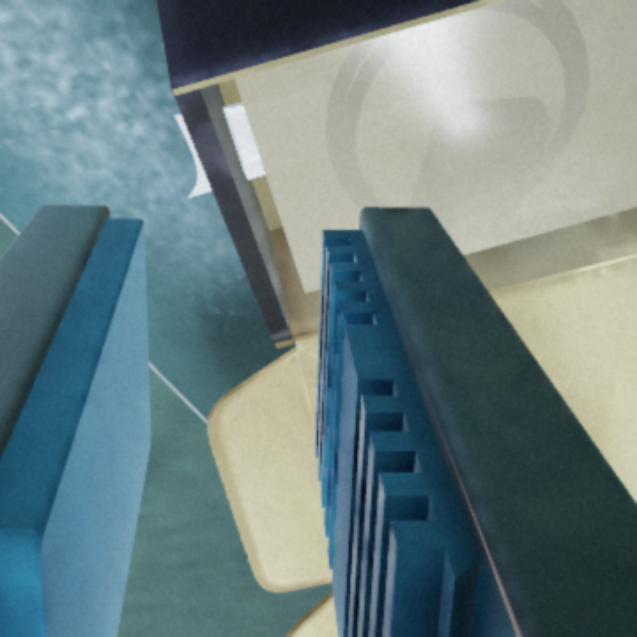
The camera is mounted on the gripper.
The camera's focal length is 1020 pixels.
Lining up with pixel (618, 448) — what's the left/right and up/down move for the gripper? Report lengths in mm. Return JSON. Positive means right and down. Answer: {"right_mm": 101, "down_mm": 100}
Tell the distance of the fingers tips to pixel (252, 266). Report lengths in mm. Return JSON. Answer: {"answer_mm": 128}
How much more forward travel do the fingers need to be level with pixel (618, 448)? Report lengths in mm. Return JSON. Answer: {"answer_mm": 159}
